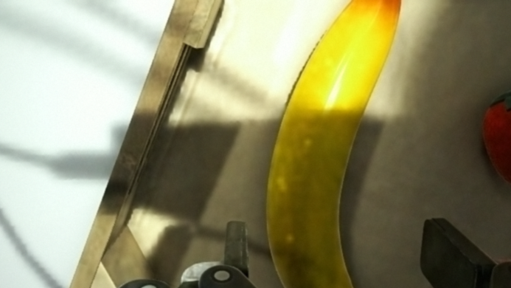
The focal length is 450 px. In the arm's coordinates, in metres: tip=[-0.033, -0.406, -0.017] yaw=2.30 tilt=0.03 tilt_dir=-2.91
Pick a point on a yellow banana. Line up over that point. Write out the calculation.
Yellow banana: at (309, 222)
Where the gripper would land: (313, 201)
Error right in the picture ~ -0.001 m
Error up in the picture ~ -0.010 m
Picture right, in the arm's axes = (cos(yaw), sin(yaw)) = (cos(2.30), sin(2.30)) = (-0.666, 0.746)
Picture up, in the arm's axes = (-sin(yaw), cos(yaw)) = (-0.746, -0.666)
Move = error right * picture right + error up * picture up = -0.001 * (-0.666, 0.746) + (-0.010) * (-0.746, -0.666) = (0.008, 0.006) m
New position = tip + move = (-0.033, -0.406) + (0.008, 0.006) = (-0.025, -0.400) m
Distance to move = sqrt(0.008**2 + 0.006**2) = 0.010 m
Lined up already (within 0.02 m)? 0.010 < 0.02, so yes
